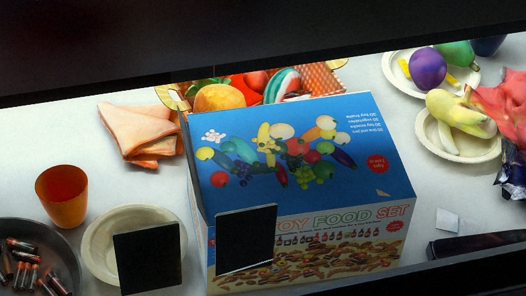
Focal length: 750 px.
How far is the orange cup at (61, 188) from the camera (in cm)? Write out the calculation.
Physical size ≈ 9.7 cm
Opposite edges: (61, 164), (61, 227)
Apparent size = 227 - 164 = 63 px
Distance from the camera = focal length * physical size / apparent size = 750 * 9.7 / 63 = 115.5 cm
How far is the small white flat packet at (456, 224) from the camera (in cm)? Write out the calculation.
Physical size ≈ 7.2 cm
Opposite edges: (435, 218), (482, 231)
Apparent size = sqrt((482 - 435)^2 + (231 - 218)^2) = 49 px
Distance from the camera = focal length * physical size / apparent size = 750 * 7.2 / 49 = 110.2 cm
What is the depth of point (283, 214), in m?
0.978
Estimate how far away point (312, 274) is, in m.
1.084
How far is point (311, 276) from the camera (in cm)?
108.7
